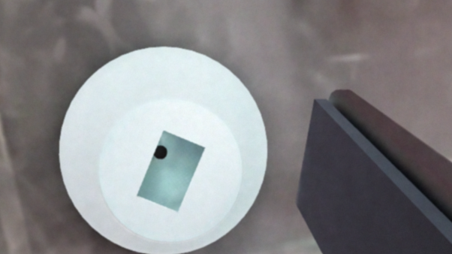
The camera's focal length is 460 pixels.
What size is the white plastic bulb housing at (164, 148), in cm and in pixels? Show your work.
Actual size ≈ 5.5 cm
Edge pixels: (89, 224), (236, 77)
Size in the image = √((236 - 89)² + (224 - 77)²) = 208 px
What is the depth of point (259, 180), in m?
0.127
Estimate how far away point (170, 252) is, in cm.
13.1
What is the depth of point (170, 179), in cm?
13.2
